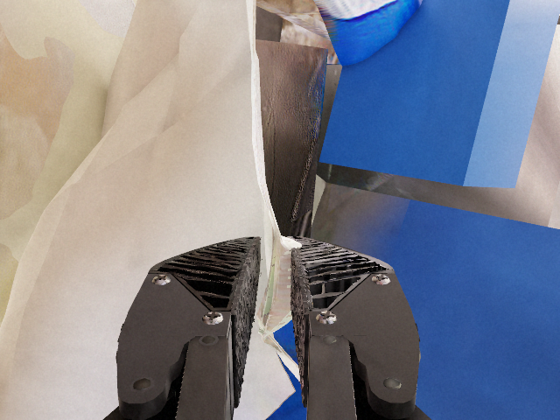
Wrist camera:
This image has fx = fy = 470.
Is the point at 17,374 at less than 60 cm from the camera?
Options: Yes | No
Yes

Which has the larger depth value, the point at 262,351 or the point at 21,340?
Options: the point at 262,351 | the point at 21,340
the point at 21,340

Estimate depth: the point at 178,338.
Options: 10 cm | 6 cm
10 cm

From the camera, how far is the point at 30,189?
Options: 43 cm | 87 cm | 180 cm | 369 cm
43 cm

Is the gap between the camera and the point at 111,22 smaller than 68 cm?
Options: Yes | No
Yes

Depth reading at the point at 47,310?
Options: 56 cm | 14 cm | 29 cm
29 cm

